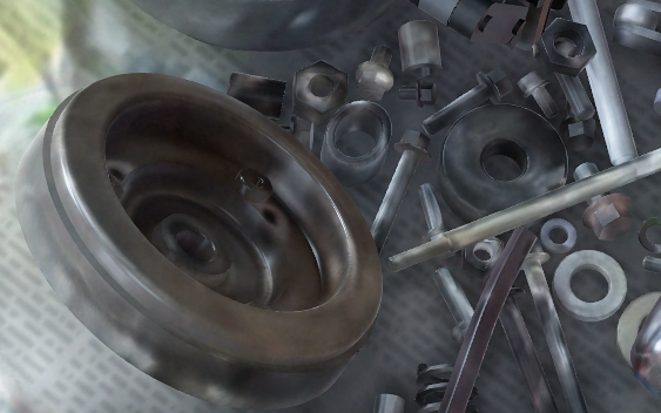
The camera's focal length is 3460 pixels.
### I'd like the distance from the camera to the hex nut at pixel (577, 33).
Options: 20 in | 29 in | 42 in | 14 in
42 in

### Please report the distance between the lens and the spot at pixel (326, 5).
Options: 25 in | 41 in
41 in

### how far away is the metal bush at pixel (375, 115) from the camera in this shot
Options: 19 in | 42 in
42 in

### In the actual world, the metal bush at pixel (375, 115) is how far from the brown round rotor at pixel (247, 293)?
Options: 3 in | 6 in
3 in

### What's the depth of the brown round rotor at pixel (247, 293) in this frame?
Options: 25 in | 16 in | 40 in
40 in

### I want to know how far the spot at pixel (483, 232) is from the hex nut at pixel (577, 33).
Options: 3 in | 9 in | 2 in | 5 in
3 in

